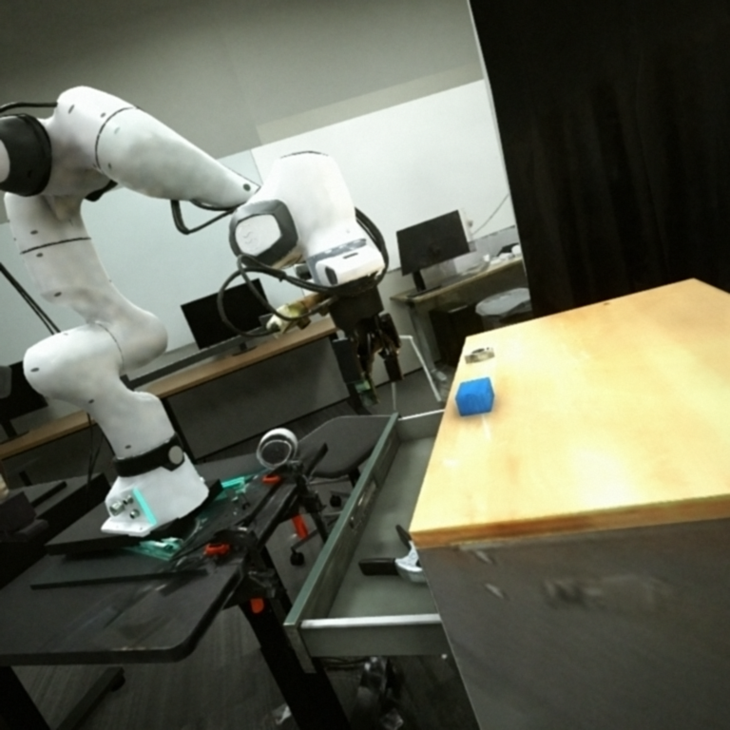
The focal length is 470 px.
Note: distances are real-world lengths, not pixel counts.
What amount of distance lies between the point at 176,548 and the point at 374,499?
36.9 centimetres

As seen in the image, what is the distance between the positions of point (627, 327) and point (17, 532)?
84.8 centimetres

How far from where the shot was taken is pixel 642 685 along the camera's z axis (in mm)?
439

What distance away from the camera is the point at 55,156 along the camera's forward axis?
2.270ft

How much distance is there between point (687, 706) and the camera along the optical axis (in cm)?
43.3

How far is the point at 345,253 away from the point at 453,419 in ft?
0.902

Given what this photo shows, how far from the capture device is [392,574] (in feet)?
2.354

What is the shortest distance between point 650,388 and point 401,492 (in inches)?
20.44

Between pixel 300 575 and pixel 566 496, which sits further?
pixel 300 575

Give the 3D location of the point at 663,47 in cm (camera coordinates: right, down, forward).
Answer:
(96.9, -103.1, 153.2)

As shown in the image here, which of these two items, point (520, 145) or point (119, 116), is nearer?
point (119, 116)

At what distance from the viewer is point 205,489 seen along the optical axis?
95.4cm

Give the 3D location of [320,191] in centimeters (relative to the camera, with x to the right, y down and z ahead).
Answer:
(-5.5, -21.7, 59.2)

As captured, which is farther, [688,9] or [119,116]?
[688,9]

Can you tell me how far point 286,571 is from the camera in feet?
6.530

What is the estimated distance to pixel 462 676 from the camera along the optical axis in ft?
1.628

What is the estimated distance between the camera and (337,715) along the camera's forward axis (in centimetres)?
105.3
